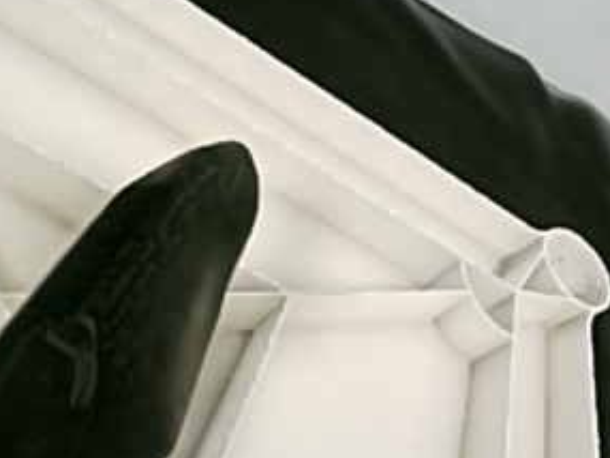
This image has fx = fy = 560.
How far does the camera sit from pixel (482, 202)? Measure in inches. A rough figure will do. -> 13 in
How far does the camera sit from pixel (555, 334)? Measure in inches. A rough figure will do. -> 14 in
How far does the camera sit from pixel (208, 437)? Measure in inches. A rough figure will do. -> 9 in
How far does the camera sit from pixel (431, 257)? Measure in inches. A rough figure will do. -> 12 in
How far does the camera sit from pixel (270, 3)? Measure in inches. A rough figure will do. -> 16 in
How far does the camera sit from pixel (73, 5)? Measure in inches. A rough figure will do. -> 13 in
